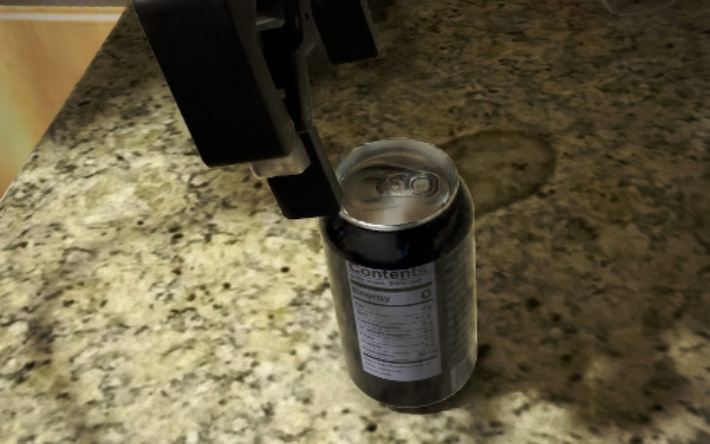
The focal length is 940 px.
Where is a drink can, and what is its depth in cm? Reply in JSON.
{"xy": [382, 255], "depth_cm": 37.2}
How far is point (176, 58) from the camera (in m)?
0.26
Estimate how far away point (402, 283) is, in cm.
38.0
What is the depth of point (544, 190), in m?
0.55
